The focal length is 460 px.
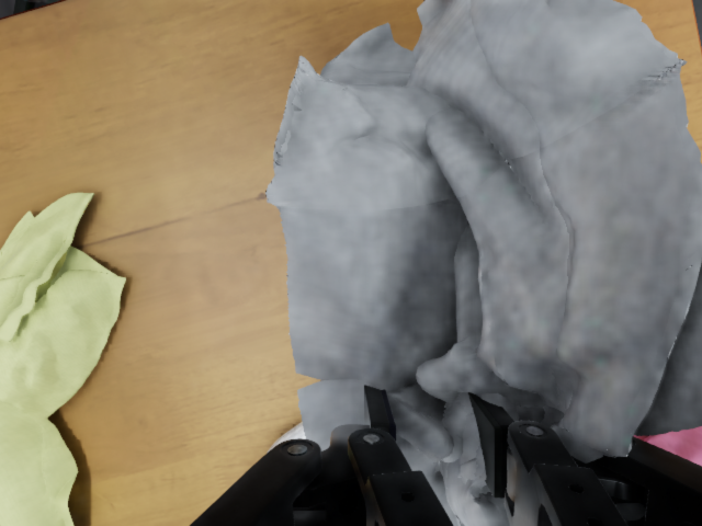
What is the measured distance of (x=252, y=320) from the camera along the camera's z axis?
30.0 centimetres

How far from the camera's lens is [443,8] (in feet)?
0.566

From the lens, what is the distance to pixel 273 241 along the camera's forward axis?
0.295 m

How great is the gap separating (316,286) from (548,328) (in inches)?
2.62

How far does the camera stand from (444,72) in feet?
0.470

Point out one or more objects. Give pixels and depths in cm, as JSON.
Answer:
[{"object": "yellow-green cloth", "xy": [18, 366], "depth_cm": 26.6}]

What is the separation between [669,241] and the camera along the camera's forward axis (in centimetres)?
10.0

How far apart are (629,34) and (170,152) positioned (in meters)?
0.249

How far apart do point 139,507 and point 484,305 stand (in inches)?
11.63

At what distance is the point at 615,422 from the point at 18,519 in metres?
0.333

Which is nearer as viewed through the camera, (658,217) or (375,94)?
(658,217)

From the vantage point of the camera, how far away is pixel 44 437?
28.8 cm

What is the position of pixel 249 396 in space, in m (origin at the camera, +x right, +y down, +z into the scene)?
(-0.067, 0.088, 0.305)

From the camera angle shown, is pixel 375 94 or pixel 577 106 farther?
pixel 375 94

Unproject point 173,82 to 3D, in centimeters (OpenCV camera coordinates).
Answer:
(-10.9, -11.0, 28.2)

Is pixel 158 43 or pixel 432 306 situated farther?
pixel 158 43

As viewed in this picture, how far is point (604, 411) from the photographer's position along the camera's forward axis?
0.111 meters

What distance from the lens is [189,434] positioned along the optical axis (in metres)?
0.307
